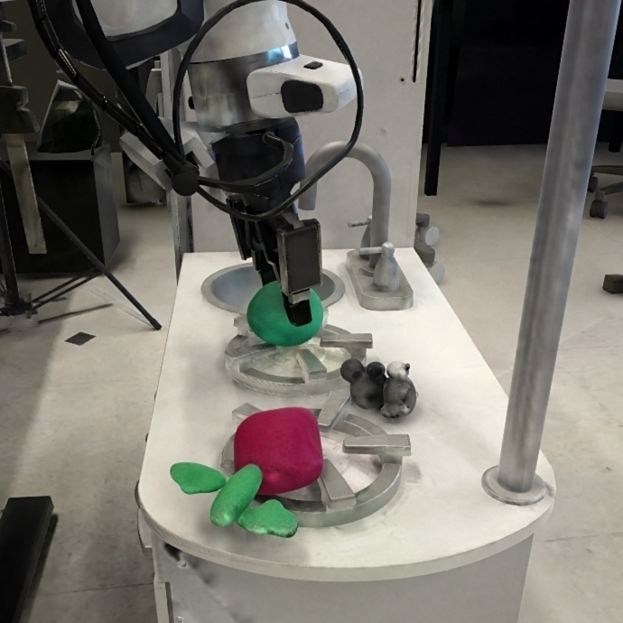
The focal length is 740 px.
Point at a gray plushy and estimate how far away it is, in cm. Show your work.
Pixel: (368, 378)
Edges: (350, 387), (416, 391)
Apparent size = √((416 − 350)² + (391 − 387)²) = 66 px
Real size ≈ 5.4 cm
Depth = focal length × real size / apparent size = 740 × 5.4 / 66 = 60.5 cm
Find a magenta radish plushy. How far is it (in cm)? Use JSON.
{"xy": [279, 457], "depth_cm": 47.3}
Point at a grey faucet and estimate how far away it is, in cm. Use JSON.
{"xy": [376, 171], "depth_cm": 80.5}
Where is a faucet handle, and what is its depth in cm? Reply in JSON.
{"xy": [385, 282], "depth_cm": 80.3}
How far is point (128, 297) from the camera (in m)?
1.765
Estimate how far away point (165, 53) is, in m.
0.860
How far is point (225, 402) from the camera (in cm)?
63.1
